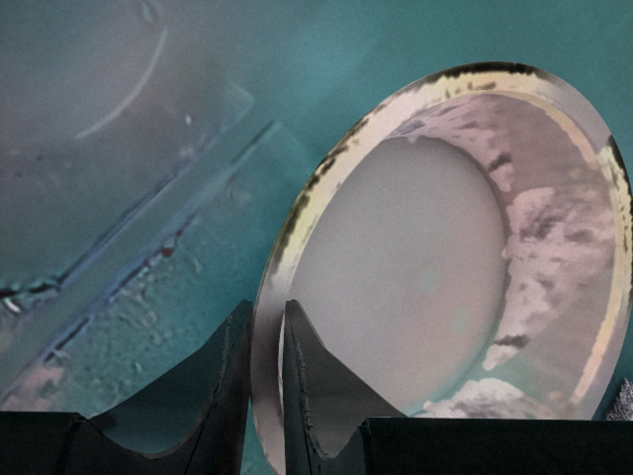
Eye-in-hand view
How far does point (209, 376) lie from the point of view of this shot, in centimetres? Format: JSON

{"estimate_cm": 9.4}

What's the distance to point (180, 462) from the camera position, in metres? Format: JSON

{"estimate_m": 0.064}

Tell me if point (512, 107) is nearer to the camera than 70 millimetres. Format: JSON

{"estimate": false}

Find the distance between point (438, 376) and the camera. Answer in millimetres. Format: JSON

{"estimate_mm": 216}

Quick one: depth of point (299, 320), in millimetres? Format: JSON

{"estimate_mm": 126}

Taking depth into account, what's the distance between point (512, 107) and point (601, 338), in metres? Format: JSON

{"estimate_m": 0.088}

